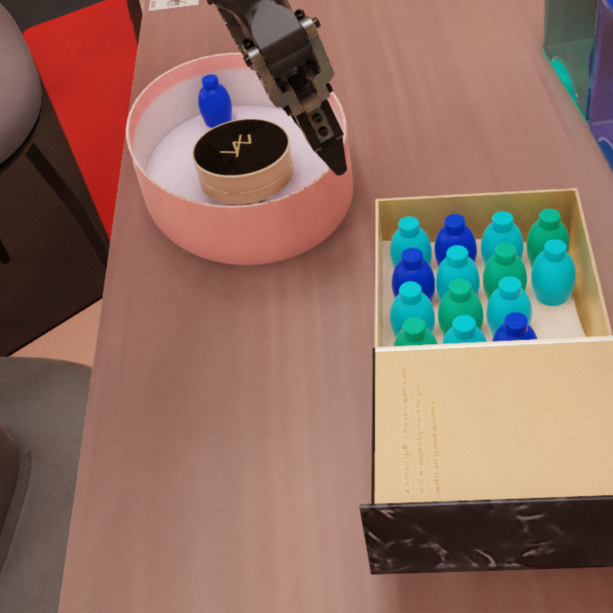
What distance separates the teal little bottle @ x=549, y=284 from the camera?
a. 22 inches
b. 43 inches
a. 22 inches
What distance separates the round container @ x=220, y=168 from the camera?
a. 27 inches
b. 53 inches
a. 27 inches
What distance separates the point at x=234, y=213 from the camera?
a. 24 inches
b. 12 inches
a. 24 inches
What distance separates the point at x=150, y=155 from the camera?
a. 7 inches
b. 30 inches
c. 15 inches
b. 30 inches
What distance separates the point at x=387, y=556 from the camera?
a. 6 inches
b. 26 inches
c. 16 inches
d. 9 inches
c. 16 inches
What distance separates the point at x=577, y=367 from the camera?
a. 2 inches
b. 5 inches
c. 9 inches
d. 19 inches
d. 19 inches
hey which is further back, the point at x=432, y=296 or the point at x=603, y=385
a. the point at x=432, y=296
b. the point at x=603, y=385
a. the point at x=432, y=296
